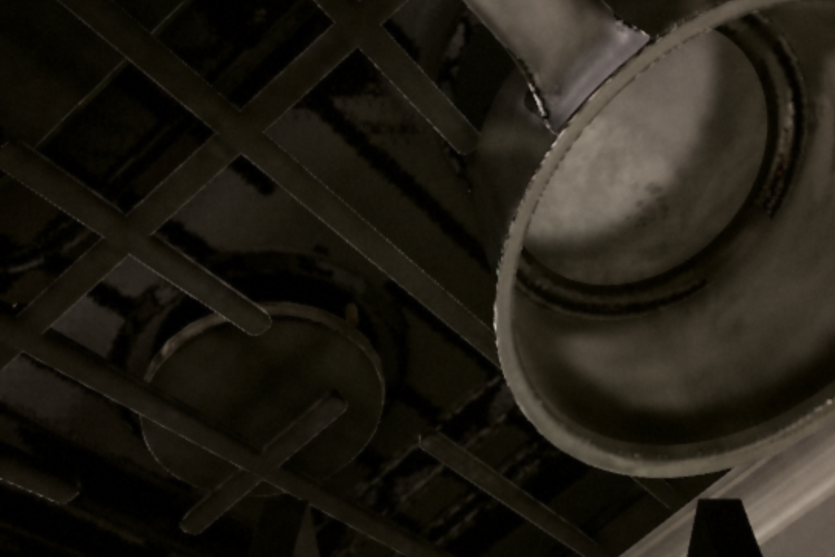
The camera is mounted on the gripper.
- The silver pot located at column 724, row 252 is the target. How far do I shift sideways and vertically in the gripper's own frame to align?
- Move the gripper 94 mm to the right and 46 mm down.
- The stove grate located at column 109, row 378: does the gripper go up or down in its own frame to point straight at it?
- In gripper coordinates, the vertical direction toward the stove grate located at column 109, row 378 is down.
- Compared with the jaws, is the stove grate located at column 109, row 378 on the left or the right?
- Easy: left.
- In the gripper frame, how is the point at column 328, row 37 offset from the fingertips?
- In the end effector's own frame, reaching the point at column 328, row 37 takes a move of 52 mm to the left, 51 mm up and 129 mm forward.
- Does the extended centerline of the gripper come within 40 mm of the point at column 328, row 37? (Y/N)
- N
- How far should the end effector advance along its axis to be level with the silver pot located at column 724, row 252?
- 162 mm along the approach axis.
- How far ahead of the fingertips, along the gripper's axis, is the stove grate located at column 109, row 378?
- That'd be 105 mm.
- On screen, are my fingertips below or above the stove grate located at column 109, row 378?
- The fingertips appear below the stove grate located at column 109, row 378 in the frame.
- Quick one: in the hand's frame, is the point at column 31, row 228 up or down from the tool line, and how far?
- The up/down move of the end effector in its own frame that lines it up with the point at column 31, row 228 is 30 mm down.
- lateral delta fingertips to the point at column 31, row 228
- Maybe 183 mm to the left.
